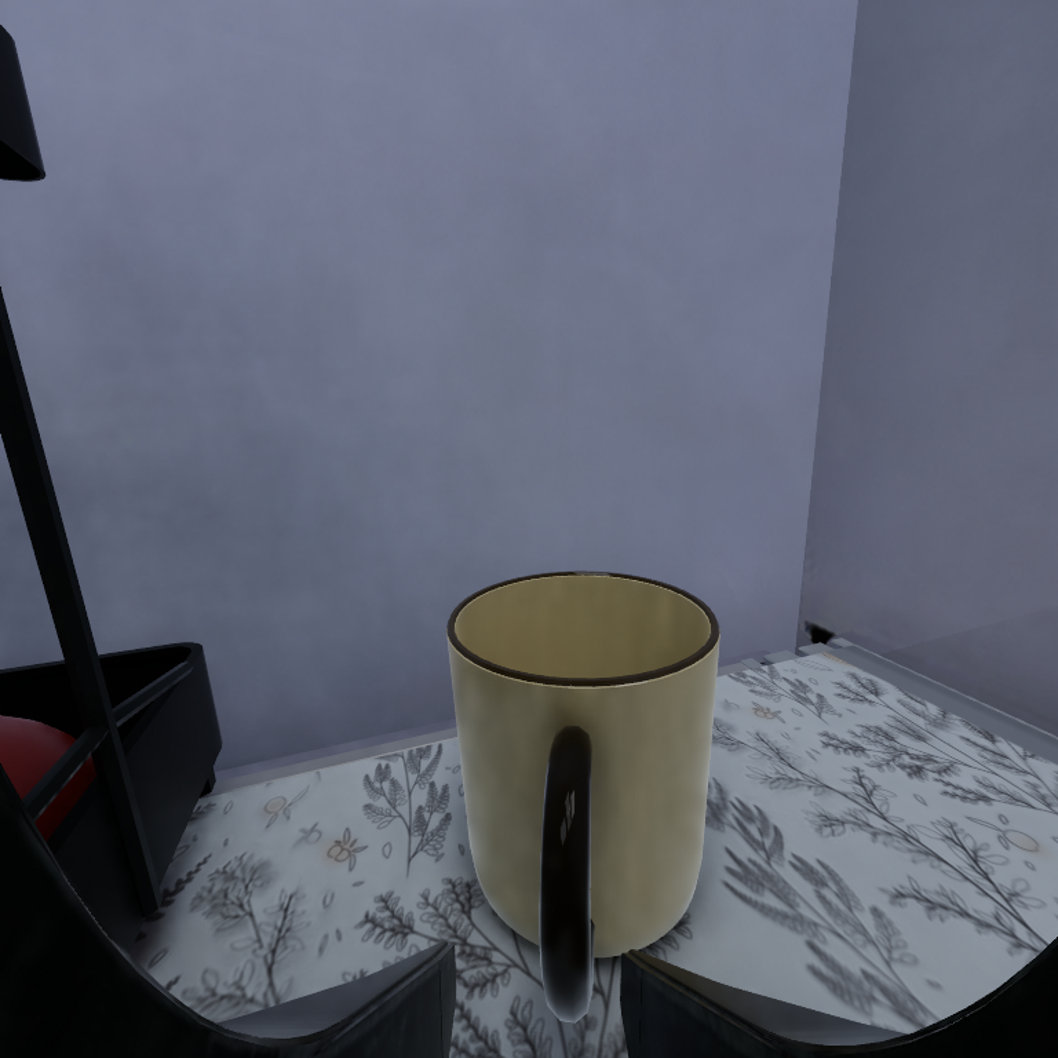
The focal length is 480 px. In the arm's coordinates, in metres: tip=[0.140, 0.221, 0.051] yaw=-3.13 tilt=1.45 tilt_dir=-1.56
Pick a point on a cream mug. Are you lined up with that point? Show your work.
Cream mug: at (548, 740)
Going straight down, the gripper lands: below the image
Offset right in the image ≈ 0.005 m
Offset up in the image ≈ 0.032 m
Image right, in the arm's axes = (cos(yaw), sin(yaw)) = (cos(-3.13), sin(-3.13)) = (-1.000, -0.012)
Image up, in the arm's axes = (-sin(yaw), cos(yaw)) = (0.012, -1.000)
Move = offset right · image right + offset up · image up = 0.005 · (-1.000, -0.012) + 0.032 · (0.012, -1.000) = (-0.005, -0.032) m
New position = tip + move = (0.140, 0.221) + (-0.005, -0.032) = (0.135, 0.189) m
Distance to move = √((-0.005)² + (-0.032)²) = 0.032 m
Lined up (within 0.02 m)? 0.032 ≥ 0.02, so no
